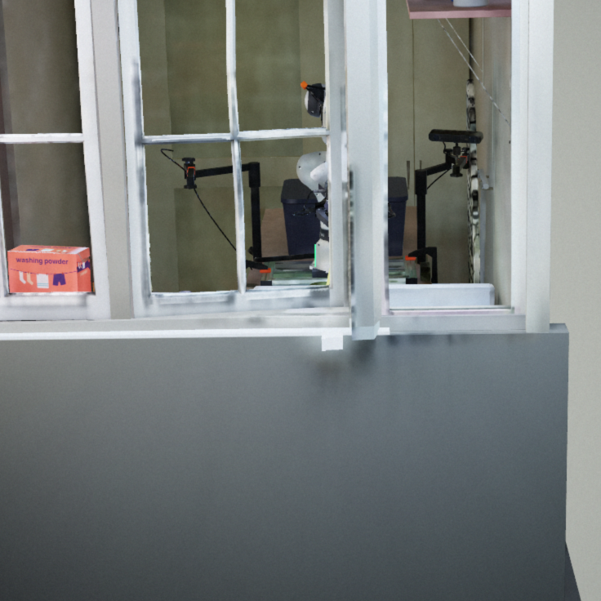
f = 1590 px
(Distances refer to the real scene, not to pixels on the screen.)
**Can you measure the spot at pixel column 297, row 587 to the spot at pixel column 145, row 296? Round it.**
0.9 metres

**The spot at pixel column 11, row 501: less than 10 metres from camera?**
yes

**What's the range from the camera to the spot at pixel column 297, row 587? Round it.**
4.3 metres

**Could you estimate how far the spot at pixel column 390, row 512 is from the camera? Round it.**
4.3 metres

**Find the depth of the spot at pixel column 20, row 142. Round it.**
4.1 metres

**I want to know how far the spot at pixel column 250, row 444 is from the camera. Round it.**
4.2 metres

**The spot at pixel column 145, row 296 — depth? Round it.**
4.2 metres

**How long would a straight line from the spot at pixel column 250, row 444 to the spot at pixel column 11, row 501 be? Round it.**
0.7 metres

